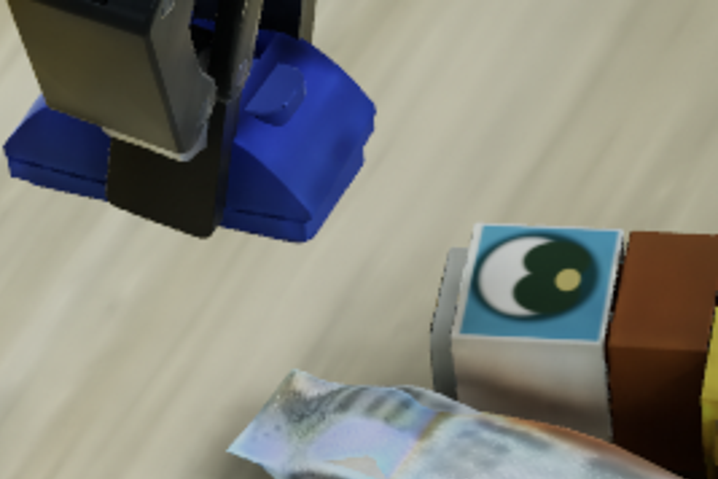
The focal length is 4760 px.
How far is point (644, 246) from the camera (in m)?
0.891
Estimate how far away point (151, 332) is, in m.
0.940
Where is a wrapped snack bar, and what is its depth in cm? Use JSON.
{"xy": [423, 477], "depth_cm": 87.0}
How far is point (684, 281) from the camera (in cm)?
88.2
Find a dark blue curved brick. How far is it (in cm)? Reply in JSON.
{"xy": [283, 189], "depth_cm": 85.9}
